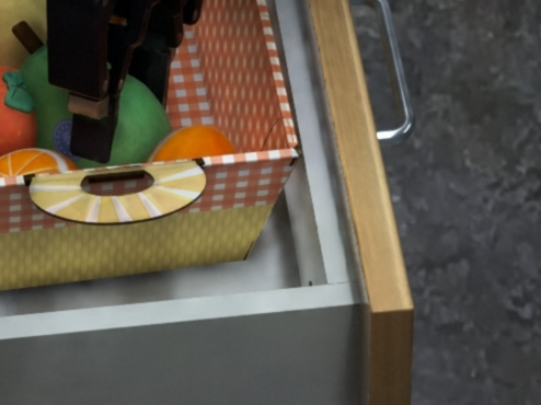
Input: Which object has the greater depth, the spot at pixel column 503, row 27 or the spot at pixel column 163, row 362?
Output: spot at pixel column 503, row 27
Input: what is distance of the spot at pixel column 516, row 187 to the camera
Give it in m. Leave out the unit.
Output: 2.55
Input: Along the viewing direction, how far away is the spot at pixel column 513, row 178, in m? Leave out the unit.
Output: 2.56
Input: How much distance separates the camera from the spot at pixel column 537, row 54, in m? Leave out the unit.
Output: 2.66
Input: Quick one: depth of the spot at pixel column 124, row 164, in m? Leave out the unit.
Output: 1.49
